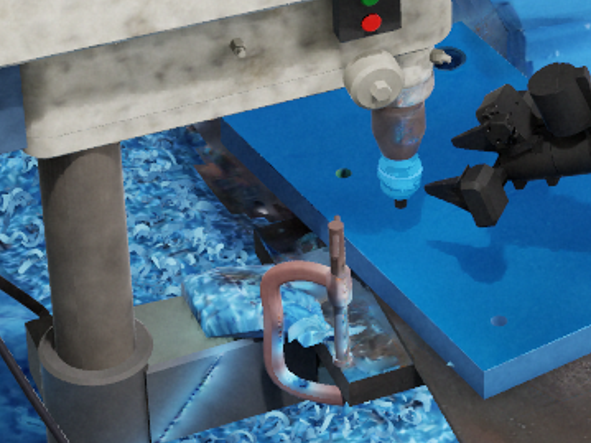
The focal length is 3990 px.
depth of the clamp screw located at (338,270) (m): 4.40
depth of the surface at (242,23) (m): 4.26
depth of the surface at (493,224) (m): 4.40
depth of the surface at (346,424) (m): 5.12
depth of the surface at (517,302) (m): 4.47
